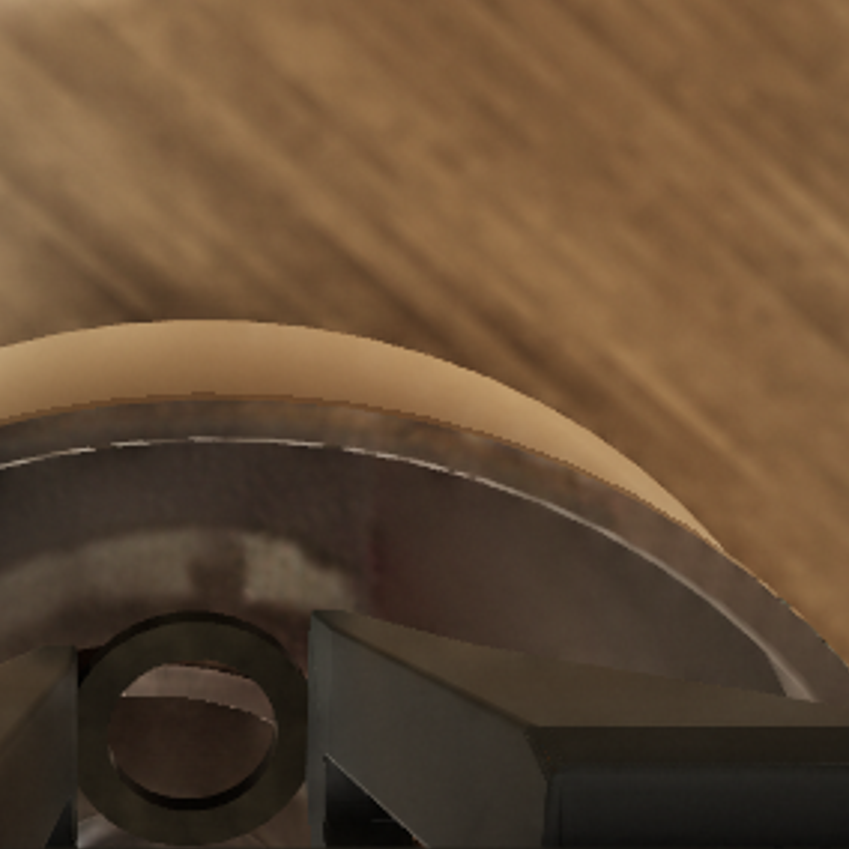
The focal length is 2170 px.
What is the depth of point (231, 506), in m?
0.203
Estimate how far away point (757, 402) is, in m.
0.216
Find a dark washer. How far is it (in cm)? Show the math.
Location: (100, 775)
Opposite edges: (78, 727), (307, 727)
Size in the image = 307 - 78 = 229 px
Real size ≈ 1.8 cm
Depth = focal length * real size / size in the image = 2170 * 1.8 / 229 = 17.1 cm
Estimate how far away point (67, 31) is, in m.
0.203
